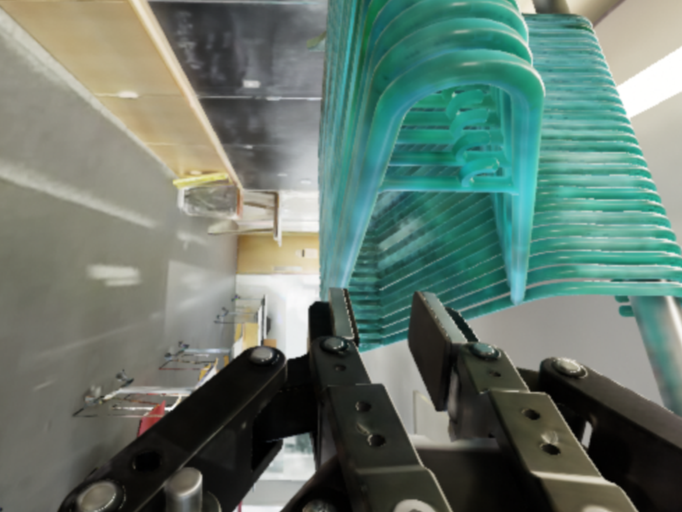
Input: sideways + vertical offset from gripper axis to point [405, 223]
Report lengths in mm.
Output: It's 74 mm to the right and 42 mm down.
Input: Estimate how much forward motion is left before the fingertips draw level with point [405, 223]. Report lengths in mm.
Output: It's 266 mm.
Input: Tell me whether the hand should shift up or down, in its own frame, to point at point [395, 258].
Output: For pointing at point [395, 258], the required vertical shift in the gripper's own frame is down.
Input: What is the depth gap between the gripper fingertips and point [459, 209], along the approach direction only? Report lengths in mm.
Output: Close to 203 mm.
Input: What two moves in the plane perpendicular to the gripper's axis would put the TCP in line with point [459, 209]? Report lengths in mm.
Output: The alignment correction needed for point [459, 209] in the end effector's frame is 101 mm to the right and 13 mm down.
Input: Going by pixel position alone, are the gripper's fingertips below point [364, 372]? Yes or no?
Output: No.
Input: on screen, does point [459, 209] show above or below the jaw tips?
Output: In the 2D image, point [459, 209] is above the jaw tips.
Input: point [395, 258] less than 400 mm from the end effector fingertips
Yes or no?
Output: yes
